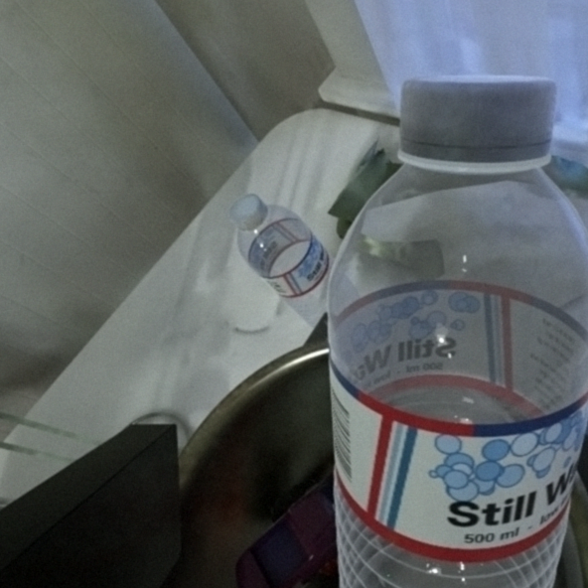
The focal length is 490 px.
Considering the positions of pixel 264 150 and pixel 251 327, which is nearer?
pixel 251 327

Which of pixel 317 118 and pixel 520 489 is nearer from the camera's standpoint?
pixel 520 489

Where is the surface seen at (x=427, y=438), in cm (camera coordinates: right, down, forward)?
(2.6, 2.8, 9.2)

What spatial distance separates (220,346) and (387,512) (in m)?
0.514

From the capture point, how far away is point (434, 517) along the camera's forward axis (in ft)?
0.328

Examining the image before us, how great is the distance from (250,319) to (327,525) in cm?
43.1

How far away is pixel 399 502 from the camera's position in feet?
0.339

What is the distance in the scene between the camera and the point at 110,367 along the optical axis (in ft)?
2.237

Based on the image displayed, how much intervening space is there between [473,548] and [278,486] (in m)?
0.148

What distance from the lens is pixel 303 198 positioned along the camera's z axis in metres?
0.670

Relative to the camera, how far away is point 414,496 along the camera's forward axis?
100 mm

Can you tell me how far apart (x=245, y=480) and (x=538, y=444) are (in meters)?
0.158

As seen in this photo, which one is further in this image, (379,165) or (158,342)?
(158,342)

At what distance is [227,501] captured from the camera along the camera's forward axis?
0.711 ft

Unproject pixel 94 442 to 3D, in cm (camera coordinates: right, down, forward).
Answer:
(-18.3, 14.0, 50.8)

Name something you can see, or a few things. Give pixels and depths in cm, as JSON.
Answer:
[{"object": "clear water bottle", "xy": [449, 407], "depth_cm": 8.7}]

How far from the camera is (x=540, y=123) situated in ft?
0.263

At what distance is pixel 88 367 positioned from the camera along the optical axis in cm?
70.1
